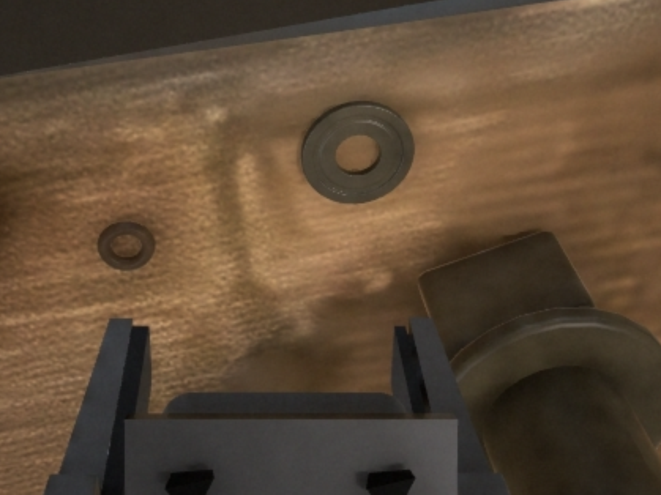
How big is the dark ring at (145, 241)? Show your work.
Actual span ≈ 1.4 cm
Edges: (98, 245), (155, 245)
Apparent span = 155 - 98 = 57 px
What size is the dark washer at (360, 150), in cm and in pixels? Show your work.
Actual span ≈ 2.8 cm
Edges: (306, 177), (408, 127)
Apparent span = sqrt((408 - 306)^2 + (177 - 127)^2) = 114 px
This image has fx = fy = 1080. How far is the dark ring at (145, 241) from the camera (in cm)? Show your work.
Distance = focal length * actual span / apparent span = 1080 * 1.4 / 57 = 26.5 cm
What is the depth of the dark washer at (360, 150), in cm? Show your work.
Distance = focal length * actual span / apparent span = 1080 * 2.8 / 114 = 26.5 cm
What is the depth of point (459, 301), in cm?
26.9
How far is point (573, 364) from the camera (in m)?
0.241
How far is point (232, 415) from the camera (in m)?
0.089
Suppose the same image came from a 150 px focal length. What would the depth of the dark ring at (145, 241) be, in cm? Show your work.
Distance = focal length * actual span / apparent span = 150 * 1.4 / 57 = 3.7 cm
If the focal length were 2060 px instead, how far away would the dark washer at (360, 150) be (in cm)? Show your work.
Distance = focal length * actual span / apparent span = 2060 * 2.8 / 114 = 50.6 cm
